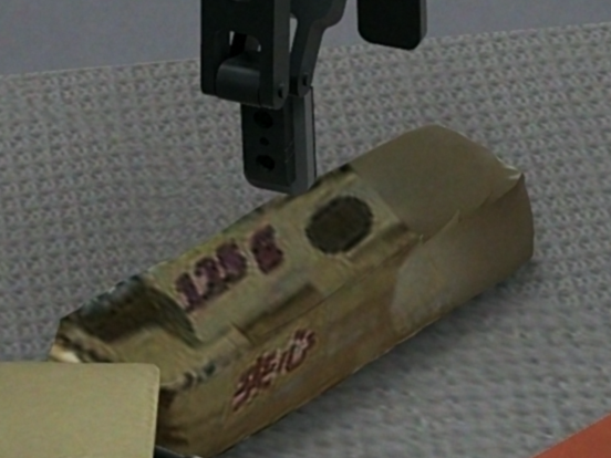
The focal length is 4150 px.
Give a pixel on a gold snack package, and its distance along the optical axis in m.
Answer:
[340,260], 1.520 m

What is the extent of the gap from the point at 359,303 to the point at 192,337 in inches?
2.82

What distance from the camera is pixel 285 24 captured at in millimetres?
1241

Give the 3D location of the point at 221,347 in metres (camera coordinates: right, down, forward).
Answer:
(-0.030, 0.042, 1.474)

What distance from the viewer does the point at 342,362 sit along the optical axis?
5.000 feet

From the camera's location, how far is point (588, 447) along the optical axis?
1487 mm

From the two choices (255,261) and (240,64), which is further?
(255,261)

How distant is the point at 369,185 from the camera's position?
1562 mm

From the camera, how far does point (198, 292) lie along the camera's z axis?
1503mm

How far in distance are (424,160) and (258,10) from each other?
0.35 metres

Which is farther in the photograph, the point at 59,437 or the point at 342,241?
the point at 342,241

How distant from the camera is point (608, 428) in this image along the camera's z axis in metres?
1.50

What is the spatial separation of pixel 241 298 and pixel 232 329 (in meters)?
0.02

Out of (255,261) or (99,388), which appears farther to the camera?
(255,261)

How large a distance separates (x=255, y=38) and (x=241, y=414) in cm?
25.0

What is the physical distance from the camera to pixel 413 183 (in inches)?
61.55

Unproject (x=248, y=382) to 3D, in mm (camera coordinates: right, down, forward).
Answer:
(-20, 55, 1486)

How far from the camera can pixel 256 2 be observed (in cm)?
123.2
